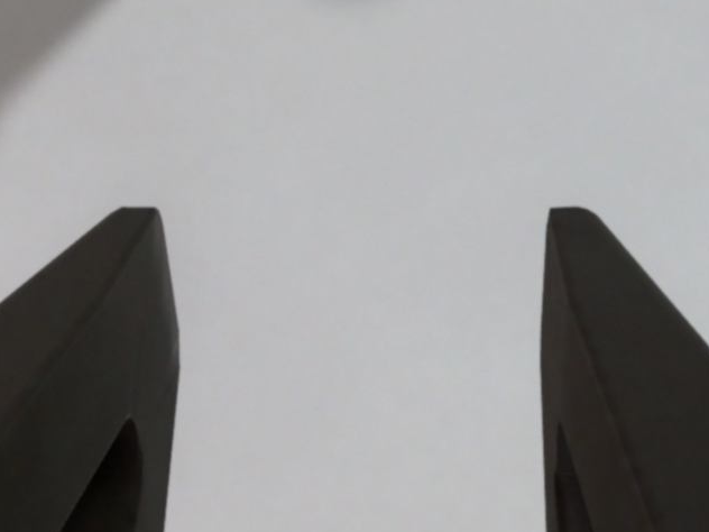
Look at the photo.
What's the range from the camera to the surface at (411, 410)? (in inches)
7.7
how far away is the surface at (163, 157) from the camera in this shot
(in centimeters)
17.3
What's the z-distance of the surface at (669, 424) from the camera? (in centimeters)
6.8
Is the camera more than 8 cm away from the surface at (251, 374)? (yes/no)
yes
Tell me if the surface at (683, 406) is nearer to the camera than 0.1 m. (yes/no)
yes
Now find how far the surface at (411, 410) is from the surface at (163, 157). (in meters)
0.048
